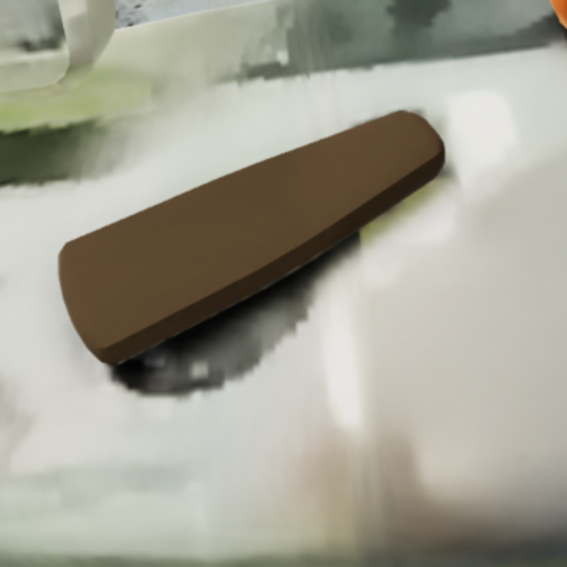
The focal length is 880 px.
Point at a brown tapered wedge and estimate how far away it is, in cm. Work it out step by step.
Pixel: (200, 247)
Opposite edges: (69, 314), (436, 131)
Apparent span = √((436 − 69)² + (314 − 131)²) = 410 px
Real span ≈ 5.8 cm
Depth = focal length × real span ÷ apparent span = 880 × 5.8 ÷ 410 = 12.4 cm
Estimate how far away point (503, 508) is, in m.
0.109
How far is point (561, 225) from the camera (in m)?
0.127
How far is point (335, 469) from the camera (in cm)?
11.2
